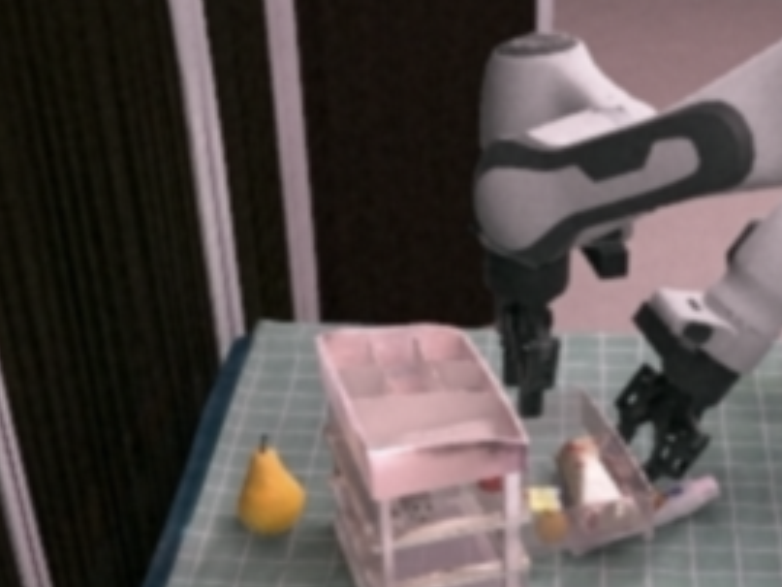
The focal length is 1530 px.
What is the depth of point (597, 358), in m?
1.96
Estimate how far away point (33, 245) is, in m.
1.61
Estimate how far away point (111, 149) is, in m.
1.74
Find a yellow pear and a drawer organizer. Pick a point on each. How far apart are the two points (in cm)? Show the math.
Yellow pear: pixel (257, 504), depth ~ 163.0 cm
Drawer organizer: pixel (402, 434), depth ~ 149.3 cm
Offset in the image plane ~ 18.1 cm
Depth offset = 163.0 - 149.3 = 13.7 cm
Distance = sqrt(offset in the image plane**2 + depth offset**2) = sqrt(18.1**2 + 13.7**2) = 22.7 cm
